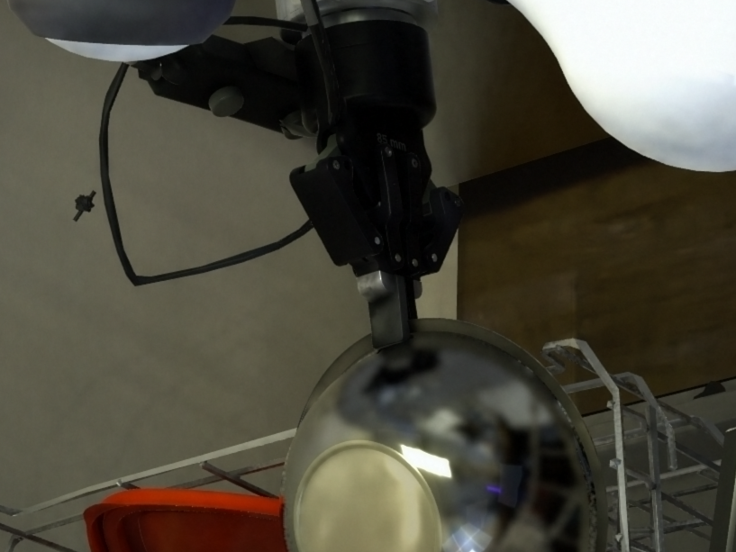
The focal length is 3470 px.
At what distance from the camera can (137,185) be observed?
2.521 m

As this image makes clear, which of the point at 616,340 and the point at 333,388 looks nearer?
the point at 333,388

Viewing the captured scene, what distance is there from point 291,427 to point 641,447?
1.049 feet

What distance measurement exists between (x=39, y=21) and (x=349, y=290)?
126.1cm

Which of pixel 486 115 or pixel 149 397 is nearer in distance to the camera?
pixel 149 397

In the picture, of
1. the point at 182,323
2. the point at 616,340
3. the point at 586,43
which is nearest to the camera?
the point at 586,43

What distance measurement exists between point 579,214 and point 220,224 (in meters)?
0.330

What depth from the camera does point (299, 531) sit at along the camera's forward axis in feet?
5.973

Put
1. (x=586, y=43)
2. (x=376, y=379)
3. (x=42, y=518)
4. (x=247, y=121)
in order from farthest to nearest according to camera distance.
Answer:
(x=42, y=518) > (x=247, y=121) > (x=376, y=379) > (x=586, y=43)

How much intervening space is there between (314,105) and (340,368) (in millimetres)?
144

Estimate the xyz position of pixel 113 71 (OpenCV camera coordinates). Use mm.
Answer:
(-186, -149, 2527)

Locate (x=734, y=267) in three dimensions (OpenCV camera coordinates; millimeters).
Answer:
(281, -6, 2657)

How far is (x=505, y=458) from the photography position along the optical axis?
5.842 ft

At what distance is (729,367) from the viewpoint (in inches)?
103.48

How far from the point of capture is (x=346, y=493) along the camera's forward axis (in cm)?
180.2

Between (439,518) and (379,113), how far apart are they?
0.242 metres

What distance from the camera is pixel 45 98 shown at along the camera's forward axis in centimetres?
245.7

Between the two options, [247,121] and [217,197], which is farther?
[217,197]

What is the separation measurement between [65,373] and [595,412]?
0.379m

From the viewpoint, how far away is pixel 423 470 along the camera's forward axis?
1774 mm

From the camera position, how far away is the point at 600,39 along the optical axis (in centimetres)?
121.4

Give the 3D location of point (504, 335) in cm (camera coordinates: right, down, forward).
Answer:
(10.9, 4.8, 277.1)

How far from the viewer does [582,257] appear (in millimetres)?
2750
